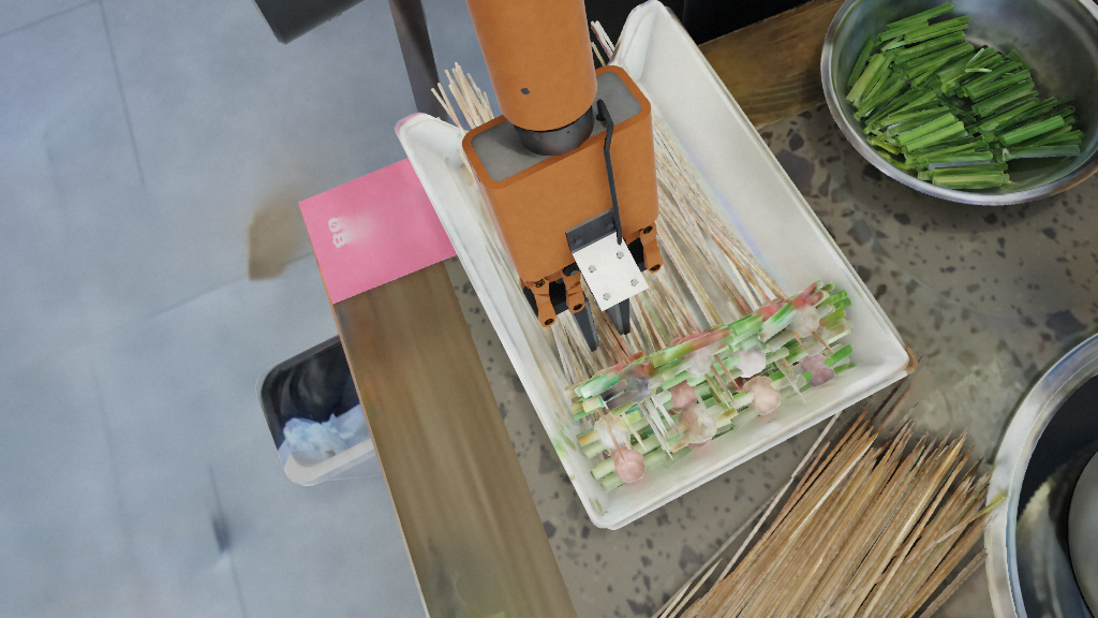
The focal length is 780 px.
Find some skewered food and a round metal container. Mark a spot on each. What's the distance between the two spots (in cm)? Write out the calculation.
Skewered food: at (613, 396), depth ≈ 49.5 cm
Round metal container: at (1035, 587), depth ≈ 57.0 cm
Offset in the image plane ≈ 34.7 cm
Depth offset = 57.0 - 49.5 = 7.5 cm
Distance = sqrt(offset in the image plane^2 + depth offset^2) = sqrt(34.7^2 + 7.5^2) = 35.5 cm
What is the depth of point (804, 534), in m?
0.535
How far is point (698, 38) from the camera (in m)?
1.020
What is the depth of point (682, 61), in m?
0.623
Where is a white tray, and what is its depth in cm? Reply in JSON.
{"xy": [443, 140], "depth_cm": 63.5}
